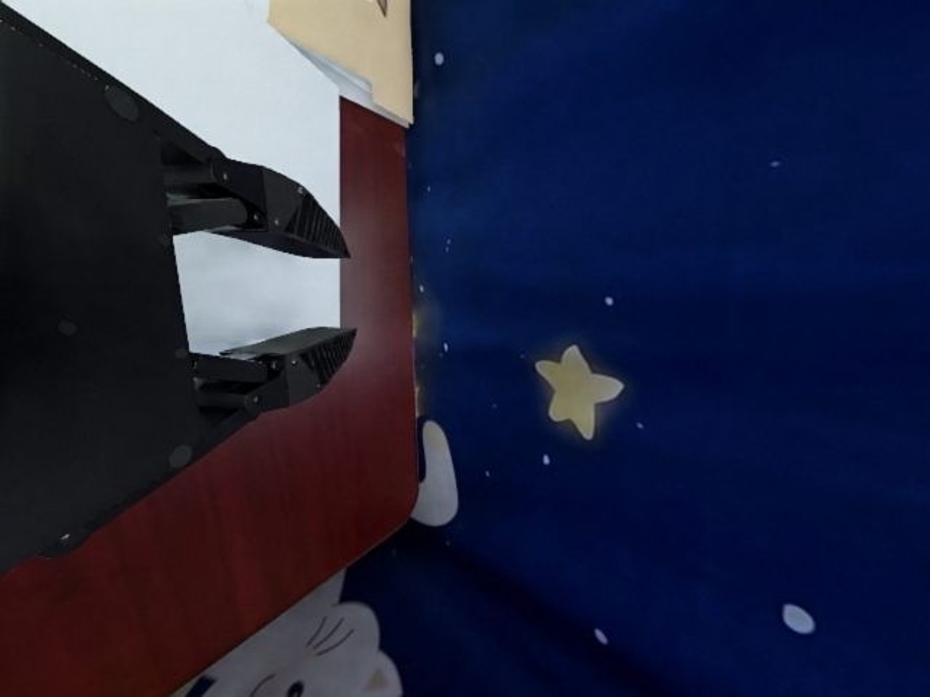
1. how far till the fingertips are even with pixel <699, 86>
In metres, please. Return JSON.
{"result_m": 0.04}
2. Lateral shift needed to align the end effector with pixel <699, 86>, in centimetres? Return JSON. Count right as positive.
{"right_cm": 21}
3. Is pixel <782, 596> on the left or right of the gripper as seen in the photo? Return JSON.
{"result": "right"}
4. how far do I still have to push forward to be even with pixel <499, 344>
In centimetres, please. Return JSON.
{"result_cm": 12}
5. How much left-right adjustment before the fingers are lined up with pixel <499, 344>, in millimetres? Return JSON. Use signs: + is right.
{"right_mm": 97}
